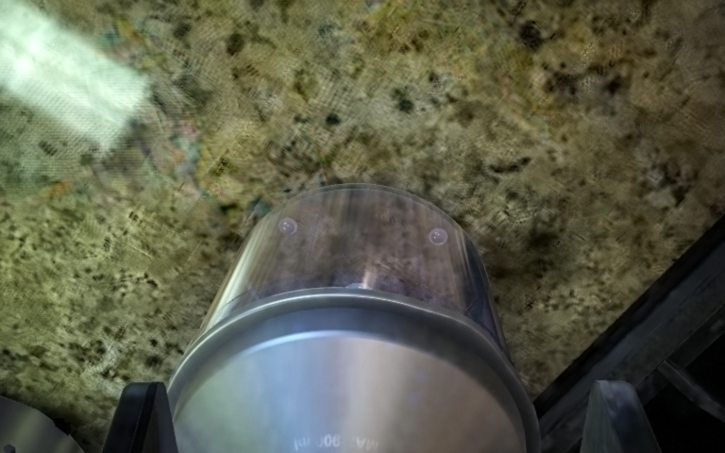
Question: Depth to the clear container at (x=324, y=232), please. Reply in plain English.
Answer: Relative to the camera, the clear container at (x=324, y=232) sits at a depth of 33.1 cm.

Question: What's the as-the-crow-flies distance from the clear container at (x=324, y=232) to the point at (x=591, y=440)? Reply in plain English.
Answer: Going straight from the clear container at (x=324, y=232) to the point at (x=591, y=440) covers 19.5 cm.

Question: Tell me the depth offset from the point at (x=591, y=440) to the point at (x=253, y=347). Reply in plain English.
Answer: With the point at (x=591, y=440) set to zero depth, the point at (x=253, y=347) sits at 13.3 cm.

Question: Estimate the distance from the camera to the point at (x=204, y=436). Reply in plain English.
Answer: The distance between the lens and the point at (x=204, y=436) is 28.4 cm.

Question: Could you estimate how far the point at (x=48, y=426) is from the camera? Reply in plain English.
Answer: From the viewpoint of this photo, the point at (x=48, y=426) is 44.7 cm away.

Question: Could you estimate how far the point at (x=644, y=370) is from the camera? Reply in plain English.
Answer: The photo places the point at (x=644, y=370) at a depth of 40.1 cm.

